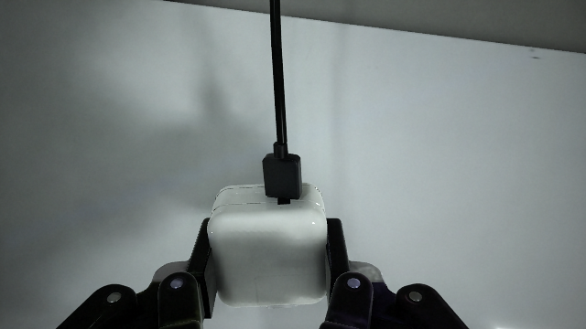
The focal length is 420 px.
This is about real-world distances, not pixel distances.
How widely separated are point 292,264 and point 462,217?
0.393 feet

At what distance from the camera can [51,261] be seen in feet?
0.780

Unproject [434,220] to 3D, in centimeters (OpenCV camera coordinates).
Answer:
(7.9, 3.1, 23.2)

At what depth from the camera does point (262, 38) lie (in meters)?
0.236

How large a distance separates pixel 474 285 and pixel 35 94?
0.889 ft

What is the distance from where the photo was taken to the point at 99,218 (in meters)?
0.237

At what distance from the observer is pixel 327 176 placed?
0.767 ft

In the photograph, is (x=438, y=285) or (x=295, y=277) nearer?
(x=295, y=277)

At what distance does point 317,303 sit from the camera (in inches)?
9.18

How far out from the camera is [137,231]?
23.7cm

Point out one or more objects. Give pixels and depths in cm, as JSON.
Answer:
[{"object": "black cable", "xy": [277, 100], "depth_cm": 14.7}, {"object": "white power adapter", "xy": [287, 235], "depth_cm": 15.2}]

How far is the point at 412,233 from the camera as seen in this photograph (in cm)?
23.2

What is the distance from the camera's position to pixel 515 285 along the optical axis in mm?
229

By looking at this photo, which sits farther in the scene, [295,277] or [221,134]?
[221,134]

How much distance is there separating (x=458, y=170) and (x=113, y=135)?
196 millimetres

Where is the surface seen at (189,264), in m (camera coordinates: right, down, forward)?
(-0.037, 0.036, 0.148)

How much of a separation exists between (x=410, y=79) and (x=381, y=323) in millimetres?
147
